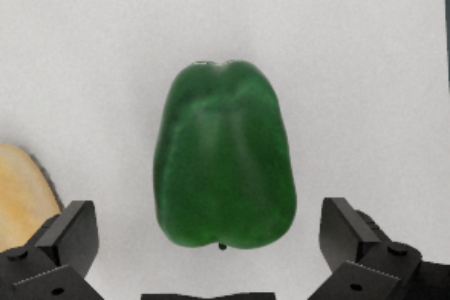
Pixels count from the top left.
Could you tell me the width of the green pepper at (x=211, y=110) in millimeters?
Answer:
63 mm
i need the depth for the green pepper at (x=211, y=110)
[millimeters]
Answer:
172 mm
